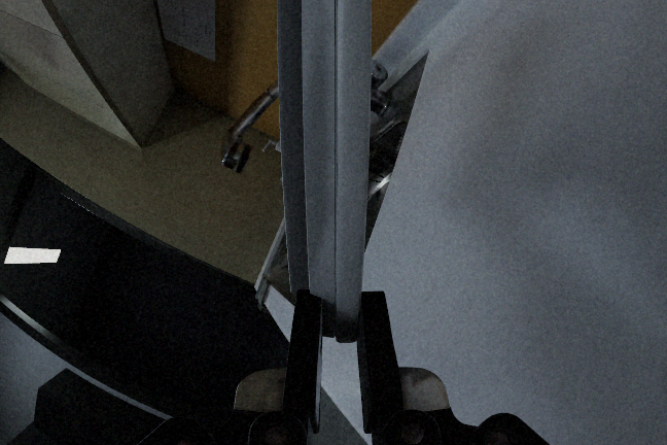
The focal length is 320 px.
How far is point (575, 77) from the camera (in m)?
0.16
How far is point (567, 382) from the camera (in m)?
0.09
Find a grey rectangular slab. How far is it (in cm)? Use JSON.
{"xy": [328, 68], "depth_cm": 6.1}
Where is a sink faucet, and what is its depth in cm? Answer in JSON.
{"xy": [231, 160], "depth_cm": 56.3}
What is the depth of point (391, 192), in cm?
38.0
